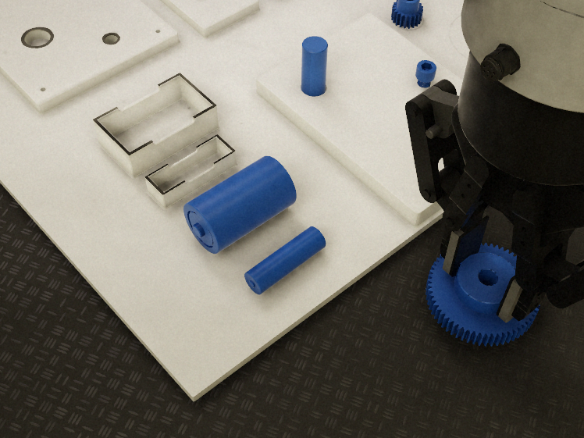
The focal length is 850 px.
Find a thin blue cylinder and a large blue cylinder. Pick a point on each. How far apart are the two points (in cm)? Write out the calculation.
Thin blue cylinder: at (283, 265), depth ≈ 47.4 cm
Large blue cylinder: at (221, 204), depth ≈ 47.2 cm
Gap in the image plane ≈ 4.8 cm
Depth gap = 47.4 - 47.2 = 0.2 cm
Distance = sqrt(gap in the image plane^2 + depth gap^2) = sqrt(4.8^2 + 0.2^2) = 4.8 cm
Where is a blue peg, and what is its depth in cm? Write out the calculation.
Pixel: (313, 81)
Edges: (312, 96), (315, 36)
Span in pixels = sqrt((315 - 312)^2 + (96 - 36)^2) = 60 px
True span ≈ 4.0 cm
Depth = focal length * true span / span in pixels = 850 * 4.0 / 60 = 56.7 cm
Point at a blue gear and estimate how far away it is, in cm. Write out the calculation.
Pixel: (409, 11)
Edges: (391, 8), (422, 8)
Span in pixels = 422 - 391 = 31 px
True span ≈ 2.2 cm
Depth = focal length * true span / span in pixels = 850 * 2.2 / 31 = 60.3 cm
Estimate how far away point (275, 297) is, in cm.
47.7
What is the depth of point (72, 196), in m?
0.512
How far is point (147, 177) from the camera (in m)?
0.506
